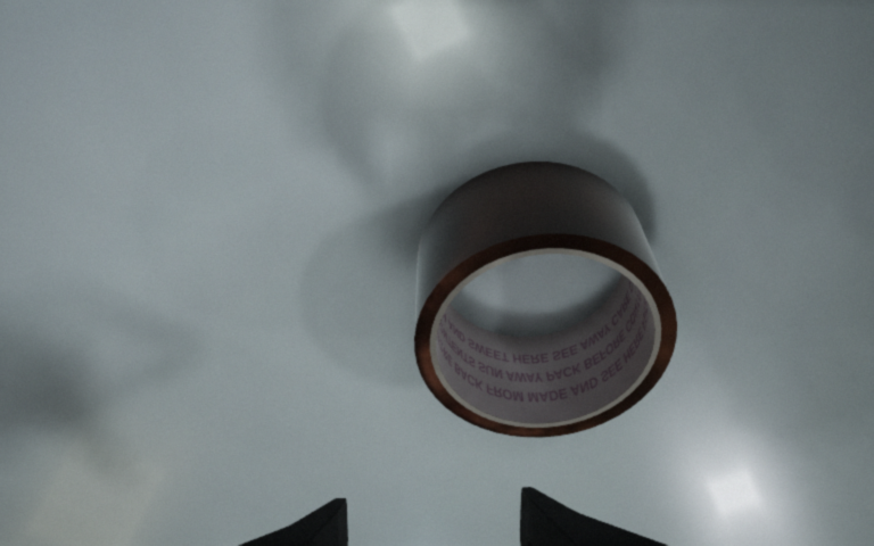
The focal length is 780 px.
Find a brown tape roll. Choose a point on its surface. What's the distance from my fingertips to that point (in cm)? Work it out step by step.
Where the fingertips would meet: pixel (433, 516), depth ≈ 19.2 cm
Brown tape roll: pixel (602, 367), depth ≈ 28.4 cm
Forward = object depth − fingertip depth = 28.4 − 19.2 = 9.2 cm
Right of the fingertips ≈ 6.1 cm
Down from the fingertips ≈ -2.5 cm
Distance = √(forward² + right² + down²) = √(9.2² + 6.1² + (-2.5)²) = 11.3 cm
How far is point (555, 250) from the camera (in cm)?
23.5
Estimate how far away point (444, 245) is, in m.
0.255
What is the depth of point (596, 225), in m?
0.239
